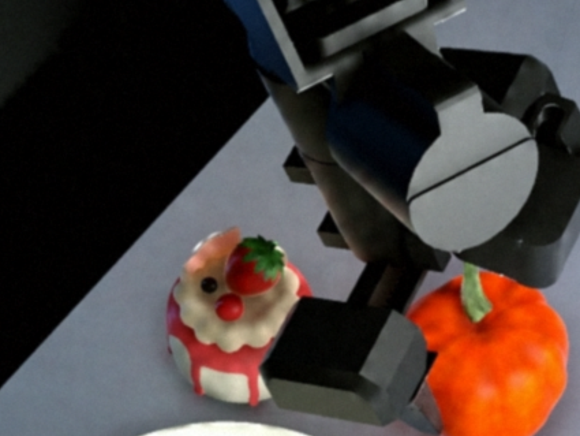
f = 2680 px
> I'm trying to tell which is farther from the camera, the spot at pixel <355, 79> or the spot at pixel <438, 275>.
The spot at pixel <438, 275>.
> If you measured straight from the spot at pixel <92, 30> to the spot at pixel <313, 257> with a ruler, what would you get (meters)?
0.36 metres.
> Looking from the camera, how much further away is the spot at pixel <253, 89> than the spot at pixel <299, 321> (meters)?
1.19 metres.
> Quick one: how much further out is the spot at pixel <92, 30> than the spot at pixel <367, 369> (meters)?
0.51 metres.
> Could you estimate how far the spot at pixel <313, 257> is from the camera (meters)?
1.27 metres.
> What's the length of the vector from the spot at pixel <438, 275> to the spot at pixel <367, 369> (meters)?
0.20 metres.
